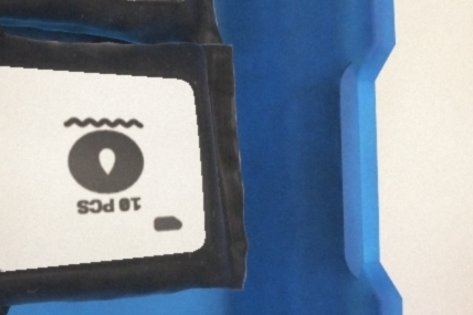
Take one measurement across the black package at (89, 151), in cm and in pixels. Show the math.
Physical size ≈ 7.7 cm
Edges: (89, 43), (89, 301)
Size in pixels = 301 - 43 = 258 px
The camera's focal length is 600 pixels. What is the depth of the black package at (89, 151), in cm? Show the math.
Depth = focal length × physical size / size in pixels = 600 × 7.7 / 258 = 17.9 cm
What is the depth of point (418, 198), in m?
0.333
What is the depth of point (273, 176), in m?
0.247
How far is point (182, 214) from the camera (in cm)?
18.5
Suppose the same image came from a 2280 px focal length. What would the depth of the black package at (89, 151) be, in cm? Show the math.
Depth = focal length × physical size / size in pixels = 2280 × 7.7 / 258 = 68.0 cm
